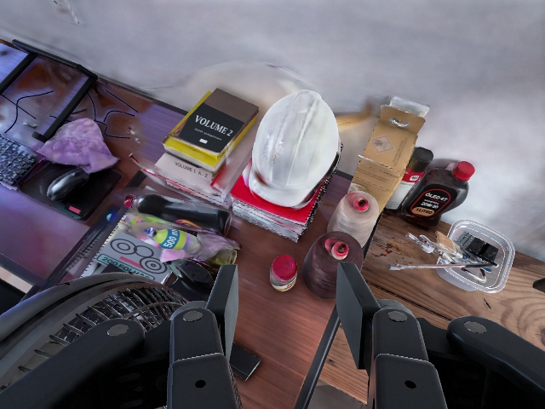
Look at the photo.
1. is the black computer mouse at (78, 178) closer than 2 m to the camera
yes
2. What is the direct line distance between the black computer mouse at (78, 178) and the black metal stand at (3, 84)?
about 0.547 m
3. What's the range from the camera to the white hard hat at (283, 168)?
about 0.706 m
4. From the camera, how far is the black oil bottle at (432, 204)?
about 0.910 m
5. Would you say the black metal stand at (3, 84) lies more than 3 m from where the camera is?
no
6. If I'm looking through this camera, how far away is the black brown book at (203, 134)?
about 0.900 m
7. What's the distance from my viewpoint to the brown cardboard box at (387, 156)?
about 0.760 m
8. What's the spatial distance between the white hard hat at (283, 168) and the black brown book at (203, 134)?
about 0.308 m
